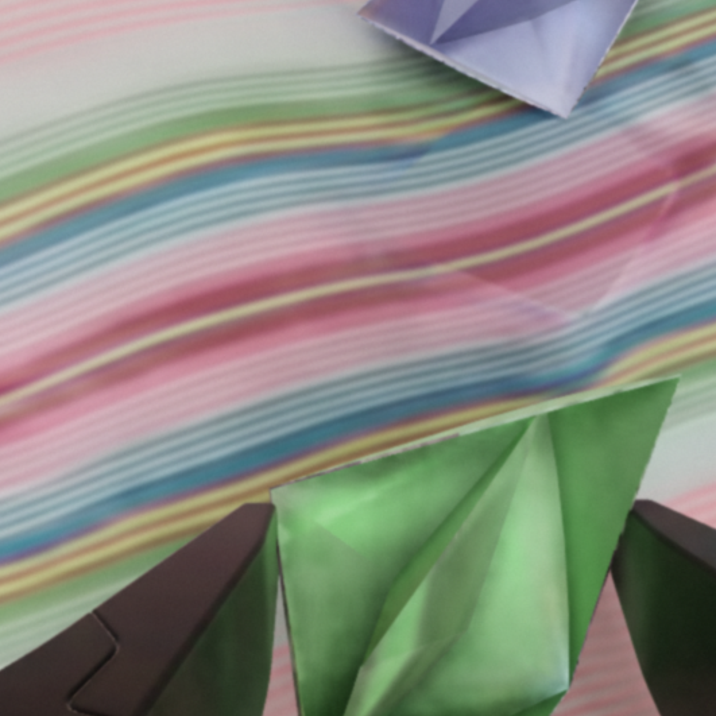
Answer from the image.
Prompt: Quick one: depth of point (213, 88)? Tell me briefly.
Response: Approximately 168 mm.

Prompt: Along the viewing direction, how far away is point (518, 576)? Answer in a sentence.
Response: The depth is 115 mm.

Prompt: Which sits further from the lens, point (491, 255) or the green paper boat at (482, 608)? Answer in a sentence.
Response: It's point (491, 255).

